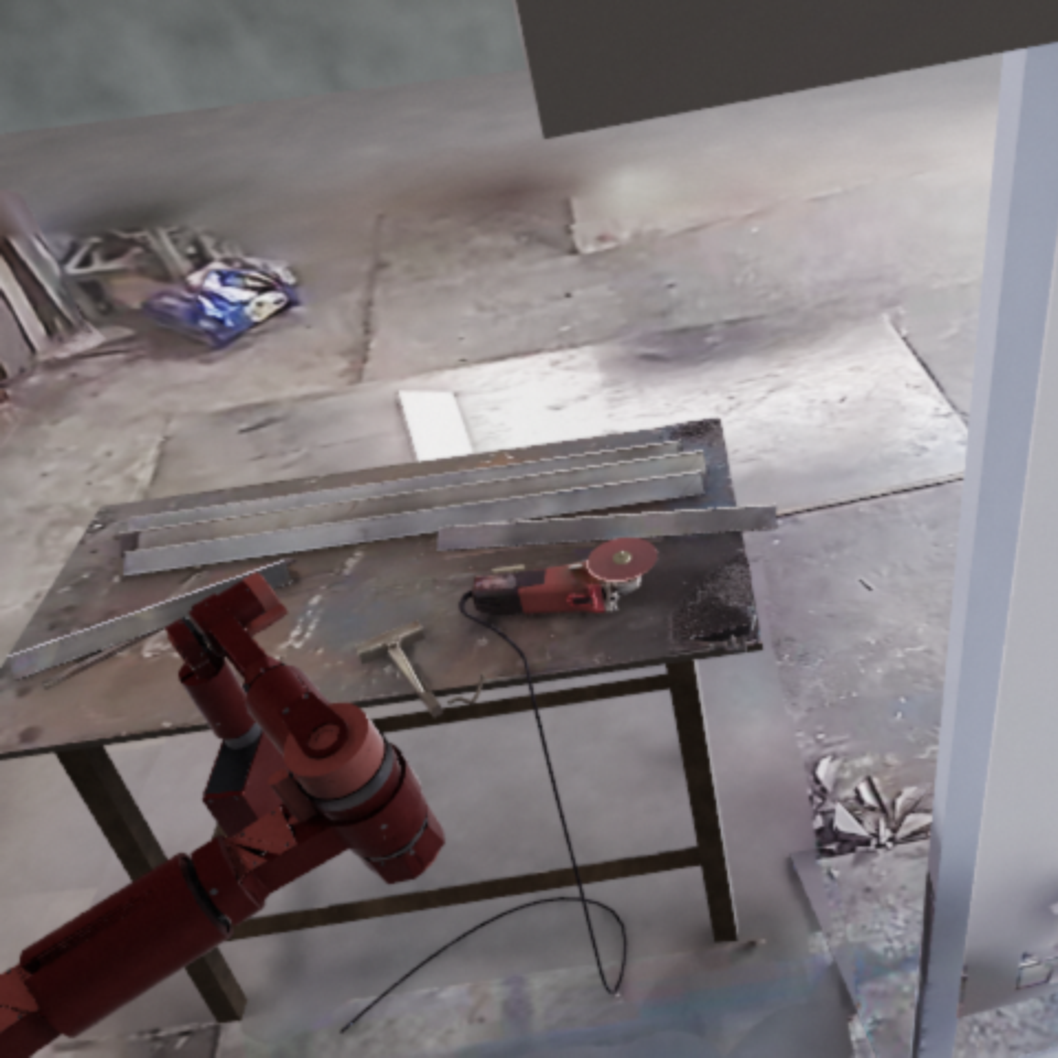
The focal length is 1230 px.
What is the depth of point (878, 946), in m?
2.24
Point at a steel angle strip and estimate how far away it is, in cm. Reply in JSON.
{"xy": [201, 534], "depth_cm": 214.0}
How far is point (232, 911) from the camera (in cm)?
89.1
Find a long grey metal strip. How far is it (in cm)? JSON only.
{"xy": [560, 532], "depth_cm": 203.2}
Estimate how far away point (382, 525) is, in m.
2.10
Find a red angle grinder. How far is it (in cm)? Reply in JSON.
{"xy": [624, 556], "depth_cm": 184.3}
